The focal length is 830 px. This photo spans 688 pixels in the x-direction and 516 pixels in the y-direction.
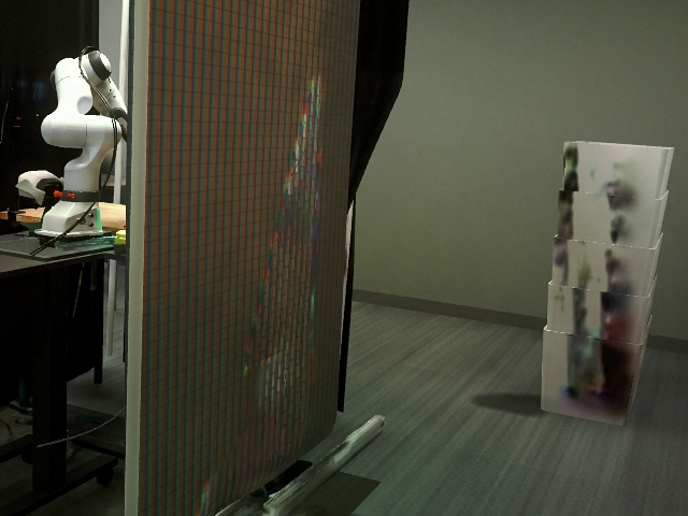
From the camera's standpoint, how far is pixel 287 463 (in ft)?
8.976

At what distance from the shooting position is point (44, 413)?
8.398 ft

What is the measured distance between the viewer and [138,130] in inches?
68.67

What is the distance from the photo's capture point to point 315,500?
289.4cm

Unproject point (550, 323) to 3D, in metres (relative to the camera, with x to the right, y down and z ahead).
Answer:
(0.974, 0.306, 3.883)

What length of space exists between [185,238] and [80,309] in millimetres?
2119

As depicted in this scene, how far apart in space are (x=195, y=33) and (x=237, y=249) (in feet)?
1.957

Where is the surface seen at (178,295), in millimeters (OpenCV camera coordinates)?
(-409, 92, 2046)

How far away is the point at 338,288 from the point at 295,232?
421 millimetres

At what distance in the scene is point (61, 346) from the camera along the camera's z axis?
8.417ft

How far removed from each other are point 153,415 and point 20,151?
1893mm

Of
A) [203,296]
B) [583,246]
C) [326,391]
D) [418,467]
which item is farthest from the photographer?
[583,246]

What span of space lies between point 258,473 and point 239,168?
95.5cm

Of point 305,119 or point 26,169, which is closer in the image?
point 305,119

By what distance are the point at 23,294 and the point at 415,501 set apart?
4.955 feet

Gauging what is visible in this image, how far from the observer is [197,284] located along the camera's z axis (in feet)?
6.933

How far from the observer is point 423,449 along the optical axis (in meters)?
3.400

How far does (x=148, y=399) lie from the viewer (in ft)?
6.503

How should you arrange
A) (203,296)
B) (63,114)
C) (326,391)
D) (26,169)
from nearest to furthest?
(203,296) < (63,114) < (326,391) < (26,169)

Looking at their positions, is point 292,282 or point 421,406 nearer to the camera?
point 292,282

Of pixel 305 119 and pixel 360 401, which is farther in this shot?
pixel 360 401

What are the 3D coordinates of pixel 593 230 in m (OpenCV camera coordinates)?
(1.135, -0.124, 3.747)

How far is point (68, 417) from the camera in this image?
3494 mm
